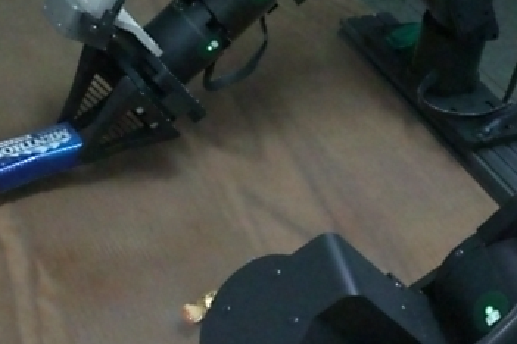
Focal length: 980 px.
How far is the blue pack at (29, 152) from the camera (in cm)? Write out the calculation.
Real size: about 3.8 cm
Opposite edges: (25, 135), (37, 179)
Size in the image = sqrt((37 - 25)^2 + (179 - 135)^2) = 46 px
Distance from the camera = focal length * real size / size in the image = 980 * 3.8 / 46 = 81.0 cm
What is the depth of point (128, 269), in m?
0.74
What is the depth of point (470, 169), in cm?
88.7
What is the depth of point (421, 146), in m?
0.91
